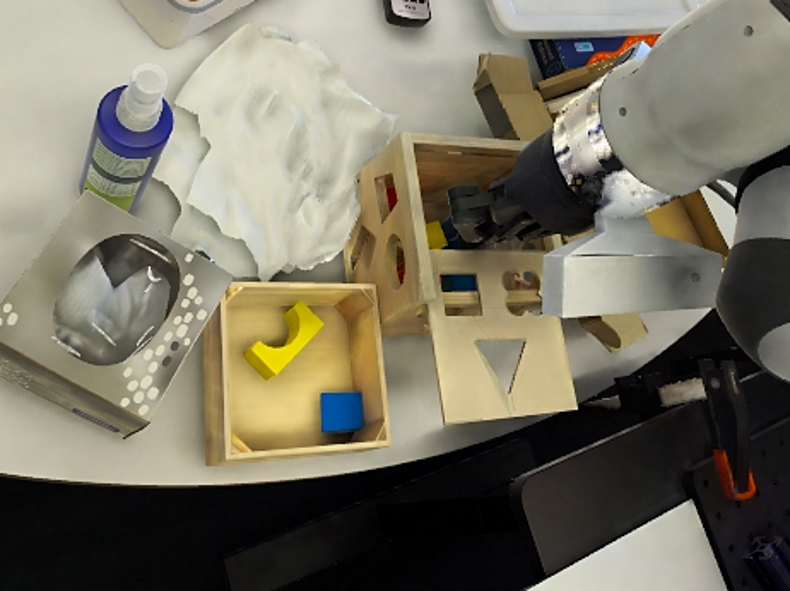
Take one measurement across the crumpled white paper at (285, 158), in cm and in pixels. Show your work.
Actual span ≈ 19.6 cm
Edges: (192, 75), (355, 221)
Apparent span = √((355 − 192)² + (221 − 75)²) = 219 px
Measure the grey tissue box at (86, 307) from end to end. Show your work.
Actual span ≈ 11.1 cm
Edges: (24, 271), (182, 363)
Apparent span = √((182 − 24)² + (363 − 271)²) = 183 px
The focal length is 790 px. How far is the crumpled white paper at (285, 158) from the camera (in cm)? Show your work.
Distance = focal length × actual span ÷ apparent span = 790 × 19.6 ÷ 219 = 70.7 cm
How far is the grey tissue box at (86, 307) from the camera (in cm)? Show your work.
Distance = focal length × actual span ÷ apparent span = 790 × 11.1 ÷ 183 = 47.9 cm
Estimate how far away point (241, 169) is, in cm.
69.4
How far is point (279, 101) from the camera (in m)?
0.722
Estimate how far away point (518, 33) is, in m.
0.861
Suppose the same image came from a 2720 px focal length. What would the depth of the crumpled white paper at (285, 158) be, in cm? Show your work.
Distance = focal length × actual span ÷ apparent span = 2720 × 19.6 ÷ 219 = 243.4 cm
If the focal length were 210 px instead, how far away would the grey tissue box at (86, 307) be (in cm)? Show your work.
Distance = focal length × actual span ÷ apparent span = 210 × 11.1 ÷ 183 = 12.7 cm
